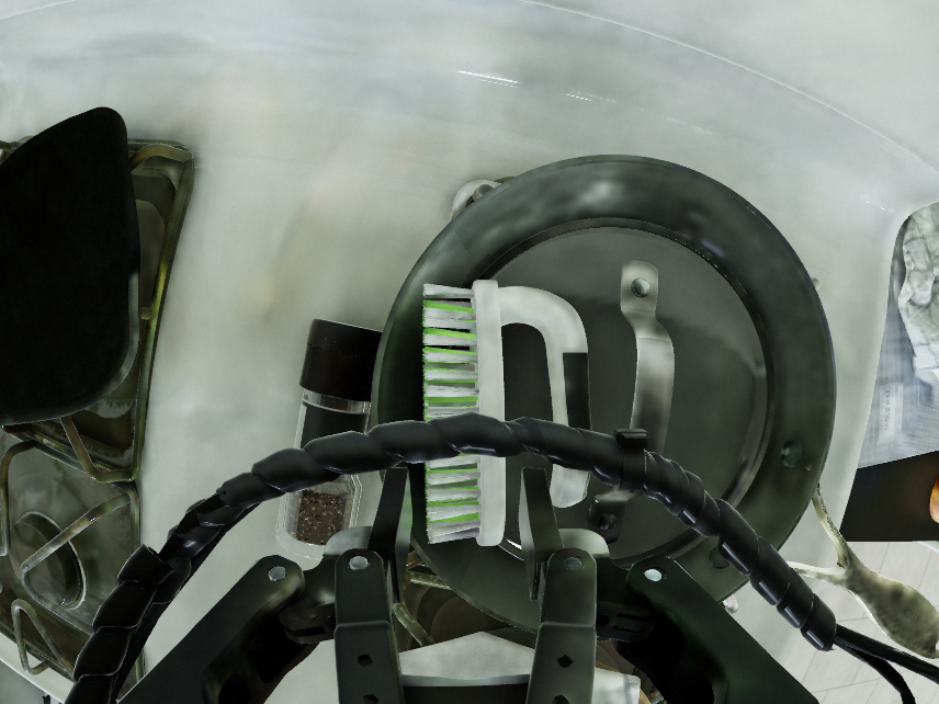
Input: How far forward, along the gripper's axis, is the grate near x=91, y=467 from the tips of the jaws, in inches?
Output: 2.5in
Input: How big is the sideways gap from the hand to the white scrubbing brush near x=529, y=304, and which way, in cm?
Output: 2.3cm right
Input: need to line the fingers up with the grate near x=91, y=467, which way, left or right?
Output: left
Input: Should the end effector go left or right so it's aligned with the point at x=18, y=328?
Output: left
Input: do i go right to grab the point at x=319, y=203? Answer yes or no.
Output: no
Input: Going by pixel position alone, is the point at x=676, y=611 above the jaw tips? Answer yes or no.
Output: no
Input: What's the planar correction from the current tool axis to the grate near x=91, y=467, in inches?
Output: 8.9in left / 2.1in down
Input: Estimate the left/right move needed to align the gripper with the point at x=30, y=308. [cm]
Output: 26.9cm left
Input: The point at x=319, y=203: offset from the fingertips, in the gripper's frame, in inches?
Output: 3.3in left / 2.9in up / 6.0in forward
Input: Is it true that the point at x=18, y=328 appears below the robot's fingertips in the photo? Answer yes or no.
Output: no
